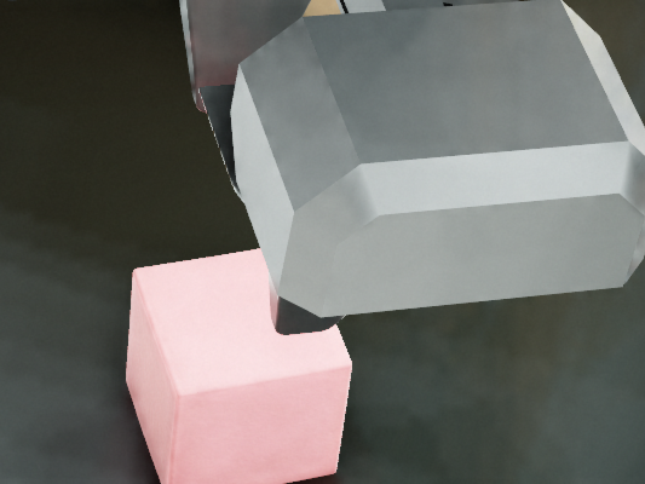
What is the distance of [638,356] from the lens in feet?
2.161

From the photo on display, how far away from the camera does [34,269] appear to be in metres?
0.661

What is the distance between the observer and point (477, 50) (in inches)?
18.76

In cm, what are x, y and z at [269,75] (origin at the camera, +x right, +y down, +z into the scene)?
(-0.8, -2.6, 47.4)

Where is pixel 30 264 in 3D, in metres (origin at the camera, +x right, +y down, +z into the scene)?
(-0.063, 0.005, 0.662)

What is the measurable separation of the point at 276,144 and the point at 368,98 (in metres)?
0.016

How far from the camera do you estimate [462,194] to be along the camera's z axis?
45.9 centimetres

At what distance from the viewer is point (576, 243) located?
473 millimetres

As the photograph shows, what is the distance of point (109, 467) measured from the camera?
0.625 metres

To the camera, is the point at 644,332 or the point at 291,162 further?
the point at 644,332

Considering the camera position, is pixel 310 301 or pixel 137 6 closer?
pixel 310 301

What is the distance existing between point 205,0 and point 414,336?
10.7 centimetres

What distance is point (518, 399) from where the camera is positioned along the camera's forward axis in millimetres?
647

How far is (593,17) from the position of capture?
0.735 meters

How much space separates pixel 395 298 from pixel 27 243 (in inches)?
8.29

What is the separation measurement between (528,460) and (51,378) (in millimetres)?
102

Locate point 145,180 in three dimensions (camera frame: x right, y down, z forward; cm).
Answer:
(-4.0, -1.4, 68.3)

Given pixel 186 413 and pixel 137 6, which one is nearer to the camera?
pixel 186 413

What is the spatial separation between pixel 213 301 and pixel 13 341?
5.6 cm

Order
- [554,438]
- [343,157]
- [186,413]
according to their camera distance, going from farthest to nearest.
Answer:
[554,438] > [186,413] > [343,157]

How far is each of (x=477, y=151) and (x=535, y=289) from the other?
1.16 inches

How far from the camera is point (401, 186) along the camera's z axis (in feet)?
1.497

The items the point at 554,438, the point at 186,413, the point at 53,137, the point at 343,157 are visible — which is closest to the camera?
the point at 343,157
